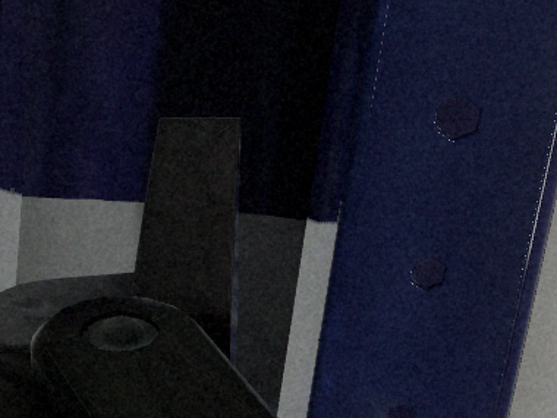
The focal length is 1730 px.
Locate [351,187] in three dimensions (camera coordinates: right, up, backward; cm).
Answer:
(0.9, 0.3, -21.6)

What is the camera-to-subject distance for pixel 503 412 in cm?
28.5

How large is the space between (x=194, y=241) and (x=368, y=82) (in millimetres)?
82

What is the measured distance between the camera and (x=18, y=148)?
248mm

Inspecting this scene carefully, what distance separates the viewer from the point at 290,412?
0.836 ft

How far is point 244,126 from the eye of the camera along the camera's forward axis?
11.65 inches

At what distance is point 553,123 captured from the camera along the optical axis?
213mm

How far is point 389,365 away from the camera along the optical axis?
0.226m

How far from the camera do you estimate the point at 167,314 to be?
116 mm

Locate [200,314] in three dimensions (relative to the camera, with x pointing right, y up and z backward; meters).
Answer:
(-0.006, -0.007, -0.121)

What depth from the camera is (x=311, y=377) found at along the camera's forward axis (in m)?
0.231

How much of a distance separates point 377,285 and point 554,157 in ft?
0.187

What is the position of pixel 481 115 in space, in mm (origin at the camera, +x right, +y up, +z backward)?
(25, 12, -212)

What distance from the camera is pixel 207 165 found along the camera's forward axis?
0.144 metres
